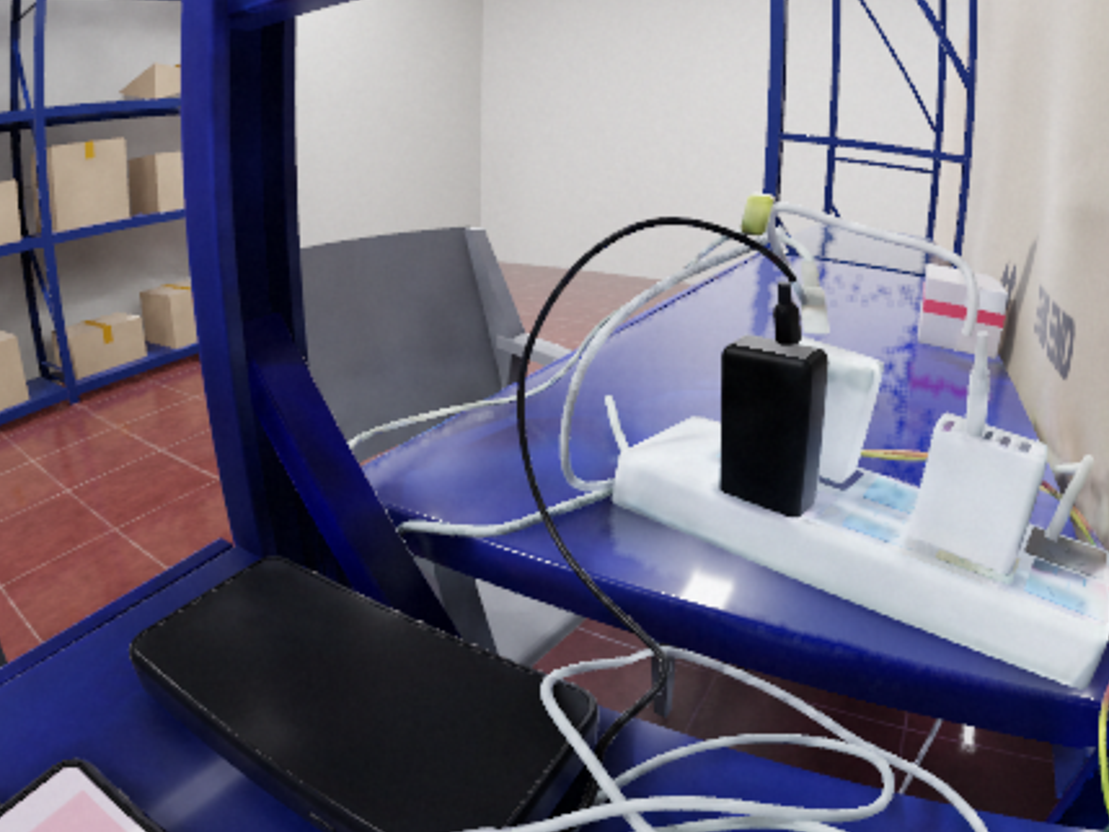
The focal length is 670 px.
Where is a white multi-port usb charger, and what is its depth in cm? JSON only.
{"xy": [983, 510], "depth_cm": 20.6}
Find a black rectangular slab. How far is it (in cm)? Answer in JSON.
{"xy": [363, 771], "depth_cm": 14.8}
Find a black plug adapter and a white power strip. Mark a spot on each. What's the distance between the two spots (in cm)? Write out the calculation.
Black plug adapter: pixel (761, 468), depth ≈ 25.6 cm
White power strip: pixel (950, 603), depth ≈ 21.5 cm
Gap in the image plane ≈ 8.2 cm
Depth gap = 25.6 − 21.5 = 4.1 cm
Straight-line distance = √(gap in the image plane² + depth gap²) = √(8.2² + 4.1²) = 9.2 cm
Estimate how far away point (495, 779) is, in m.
0.149
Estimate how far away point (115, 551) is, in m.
1.538
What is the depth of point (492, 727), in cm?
16.6
